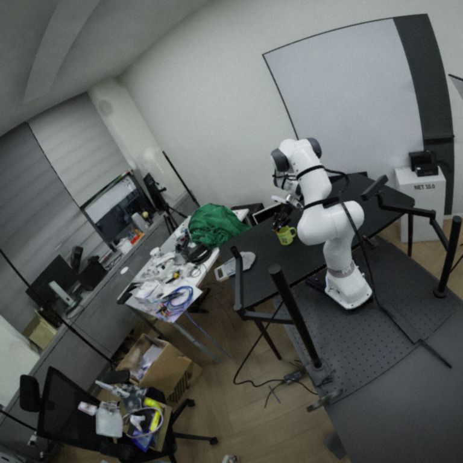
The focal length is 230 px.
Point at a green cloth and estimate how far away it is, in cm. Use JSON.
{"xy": [220, 229], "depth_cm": 182.2}
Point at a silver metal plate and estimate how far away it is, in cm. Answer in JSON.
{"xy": [228, 269], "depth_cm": 146.9}
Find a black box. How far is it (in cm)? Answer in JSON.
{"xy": [420, 160], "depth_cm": 147.3}
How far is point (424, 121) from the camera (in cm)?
133.3
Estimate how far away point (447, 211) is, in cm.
165.3
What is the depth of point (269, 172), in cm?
245.2
